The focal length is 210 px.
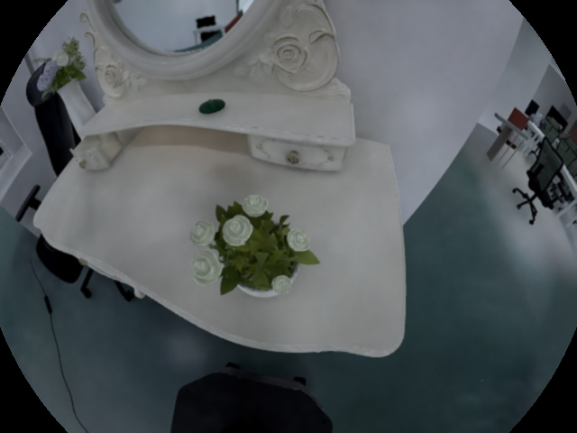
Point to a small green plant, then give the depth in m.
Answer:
[240,243], 0.171 m

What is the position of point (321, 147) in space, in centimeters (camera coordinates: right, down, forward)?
(5.6, -11.8, 34.9)

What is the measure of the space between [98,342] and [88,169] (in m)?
1.082

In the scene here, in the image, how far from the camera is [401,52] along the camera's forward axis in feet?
0.984

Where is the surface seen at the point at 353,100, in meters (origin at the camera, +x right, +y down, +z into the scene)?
(0.153, -0.272, 0.433)

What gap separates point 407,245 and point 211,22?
1364mm

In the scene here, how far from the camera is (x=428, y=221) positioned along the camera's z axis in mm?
1257

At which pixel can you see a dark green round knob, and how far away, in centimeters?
(211,103), 34.3 centimeters

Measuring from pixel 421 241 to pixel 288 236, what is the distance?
130.3 cm

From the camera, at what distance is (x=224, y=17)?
268 millimetres

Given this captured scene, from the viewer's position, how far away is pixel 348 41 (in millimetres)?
320

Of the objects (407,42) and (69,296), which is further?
(69,296)

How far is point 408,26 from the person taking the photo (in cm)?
24.7

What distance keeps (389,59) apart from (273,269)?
45.4 cm

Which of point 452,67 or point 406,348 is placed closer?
point 452,67

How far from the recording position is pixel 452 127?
0.386 meters

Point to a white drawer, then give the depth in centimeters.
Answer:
(110, 144), 39.9 centimeters

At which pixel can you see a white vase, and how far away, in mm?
[76, 110], 359 mm

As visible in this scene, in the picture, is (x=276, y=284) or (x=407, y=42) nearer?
(x=276, y=284)

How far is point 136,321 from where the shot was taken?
851 millimetres

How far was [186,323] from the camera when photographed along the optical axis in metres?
0.886
